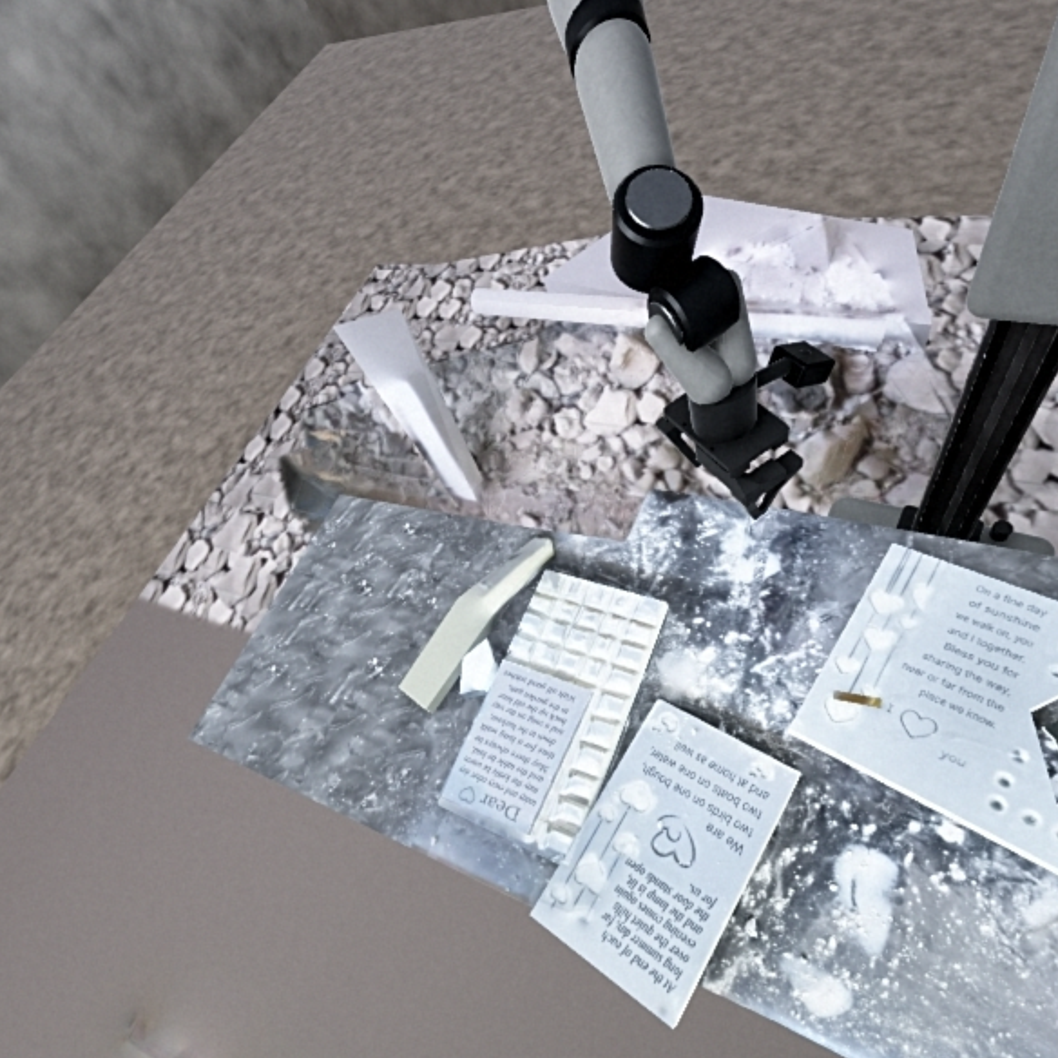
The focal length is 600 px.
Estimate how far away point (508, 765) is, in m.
0.638
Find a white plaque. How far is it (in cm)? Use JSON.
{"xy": [524, 767], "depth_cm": 63.3}
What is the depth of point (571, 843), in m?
0.588
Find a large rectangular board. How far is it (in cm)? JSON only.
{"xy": [971, 654], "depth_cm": 58.9}
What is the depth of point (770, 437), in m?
0.514
